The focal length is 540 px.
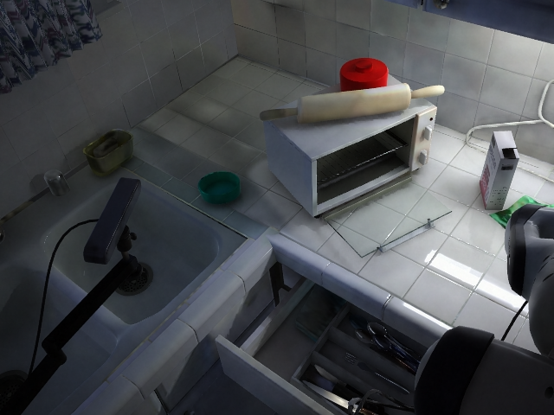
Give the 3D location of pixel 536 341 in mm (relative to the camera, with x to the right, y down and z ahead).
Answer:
(233, 121, 489)

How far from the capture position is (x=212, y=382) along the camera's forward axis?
135.1cm

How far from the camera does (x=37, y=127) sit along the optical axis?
1395 millimetres

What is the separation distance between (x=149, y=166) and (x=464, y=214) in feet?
2.774

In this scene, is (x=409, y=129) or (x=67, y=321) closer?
(x=67, y=321)

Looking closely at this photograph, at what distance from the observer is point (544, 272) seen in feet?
1.720

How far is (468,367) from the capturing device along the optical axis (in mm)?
454

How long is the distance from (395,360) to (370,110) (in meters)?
0.577

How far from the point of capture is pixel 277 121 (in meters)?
1.295

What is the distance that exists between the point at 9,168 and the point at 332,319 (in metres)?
0.893

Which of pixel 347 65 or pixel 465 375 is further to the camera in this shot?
pixel 347 65

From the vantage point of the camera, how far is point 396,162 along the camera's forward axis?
4.589 ft

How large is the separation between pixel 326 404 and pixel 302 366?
0.100 m

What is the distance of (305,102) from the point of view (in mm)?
1237

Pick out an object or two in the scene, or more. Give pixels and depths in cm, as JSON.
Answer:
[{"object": "sugar box", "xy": [497, 188], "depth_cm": 125.4}, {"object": "teal dish", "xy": [226, 181], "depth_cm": 143.7}, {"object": "sponge holder", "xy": [111, 163], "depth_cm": 149.1}, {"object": "knife", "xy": [325, 392], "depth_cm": 116.7}, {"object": "wooden rolling pin", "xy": [363, 108], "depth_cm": 124.1}]

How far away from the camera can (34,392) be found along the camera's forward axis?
788 mm

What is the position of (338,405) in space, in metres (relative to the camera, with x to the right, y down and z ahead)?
(0.131, 0.426, 1.172)

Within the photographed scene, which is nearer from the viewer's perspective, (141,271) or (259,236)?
(141,271)
